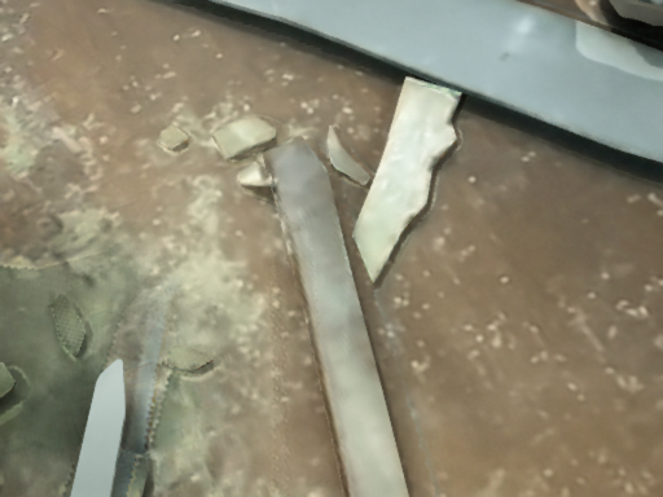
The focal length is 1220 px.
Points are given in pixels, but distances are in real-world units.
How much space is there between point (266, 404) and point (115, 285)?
0.143 ft

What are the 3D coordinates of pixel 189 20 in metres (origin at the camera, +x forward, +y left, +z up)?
(0.300, 0.035, 0.056)

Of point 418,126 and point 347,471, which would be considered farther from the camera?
point 418,126

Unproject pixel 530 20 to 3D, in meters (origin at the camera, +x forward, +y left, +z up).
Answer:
(0.290, -0.047, 0.054)

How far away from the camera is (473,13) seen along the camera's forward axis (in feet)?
0.958

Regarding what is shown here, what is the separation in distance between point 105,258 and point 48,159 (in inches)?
1.21

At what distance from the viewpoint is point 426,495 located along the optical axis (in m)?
0.237

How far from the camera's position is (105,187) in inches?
10.89

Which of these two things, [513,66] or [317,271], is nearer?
[317,271]

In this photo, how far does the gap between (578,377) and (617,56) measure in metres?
0.080

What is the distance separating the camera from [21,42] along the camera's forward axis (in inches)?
11.79

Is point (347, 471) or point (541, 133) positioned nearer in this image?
point (347, 471)

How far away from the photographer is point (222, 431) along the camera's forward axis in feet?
0.805

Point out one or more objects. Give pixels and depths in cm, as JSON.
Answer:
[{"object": "wood chip", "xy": [249, 127], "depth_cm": 28.1}]

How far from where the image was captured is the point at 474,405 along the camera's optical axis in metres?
0.245

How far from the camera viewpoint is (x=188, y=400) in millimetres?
249

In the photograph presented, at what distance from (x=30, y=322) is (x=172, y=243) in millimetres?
35

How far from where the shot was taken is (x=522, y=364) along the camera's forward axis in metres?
0.250
